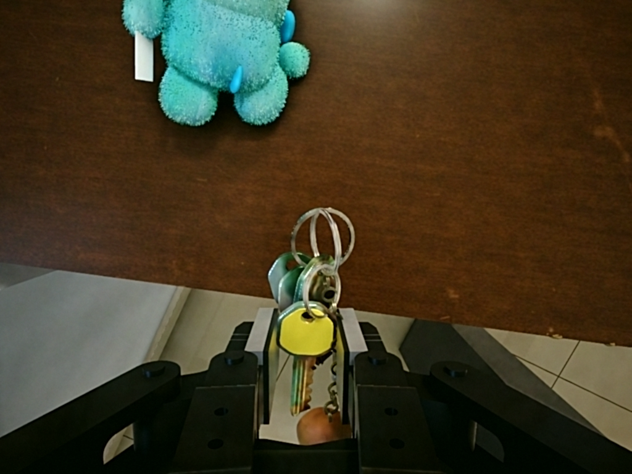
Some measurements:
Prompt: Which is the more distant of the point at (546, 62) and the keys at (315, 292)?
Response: The farther one is the point at (546, 62).

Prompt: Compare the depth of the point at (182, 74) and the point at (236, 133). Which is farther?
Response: Farther: the point at (236, 133)

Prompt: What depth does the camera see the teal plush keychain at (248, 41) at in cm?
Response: Estimated at 20.1 cm.

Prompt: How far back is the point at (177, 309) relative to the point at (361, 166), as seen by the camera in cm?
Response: Close to 71.7 cm.

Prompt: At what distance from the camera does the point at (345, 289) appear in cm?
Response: Maybe 25.7 cm.

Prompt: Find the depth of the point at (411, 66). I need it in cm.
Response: Its depth is about 24.0 cm.

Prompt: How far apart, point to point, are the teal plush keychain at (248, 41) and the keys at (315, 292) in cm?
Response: Estimated: 12.8 cm.

